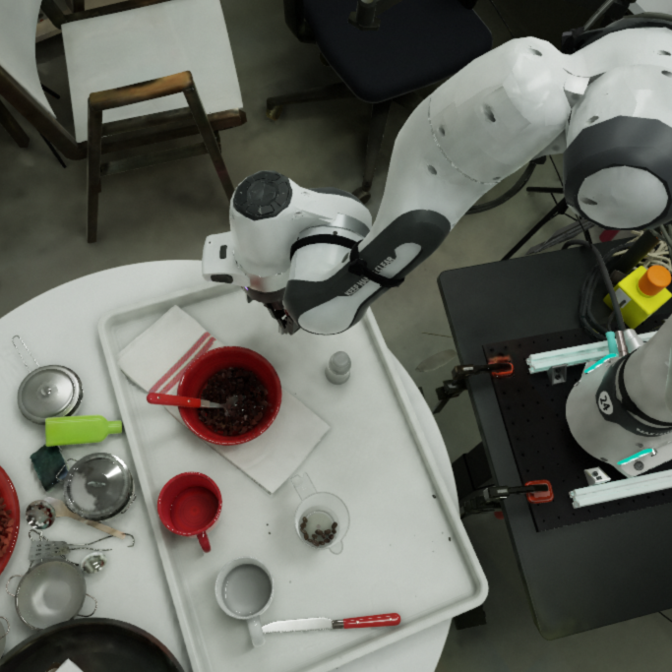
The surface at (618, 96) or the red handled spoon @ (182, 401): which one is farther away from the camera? red handled spoon @ (182, 401)
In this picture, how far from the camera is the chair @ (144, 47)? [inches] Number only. 73.9
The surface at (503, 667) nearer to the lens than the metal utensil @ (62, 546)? no
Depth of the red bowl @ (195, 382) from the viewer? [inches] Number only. 45.1
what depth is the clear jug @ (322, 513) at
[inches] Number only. 43.8
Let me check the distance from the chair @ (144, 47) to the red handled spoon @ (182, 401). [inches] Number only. 47.7
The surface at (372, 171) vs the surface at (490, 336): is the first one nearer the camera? no
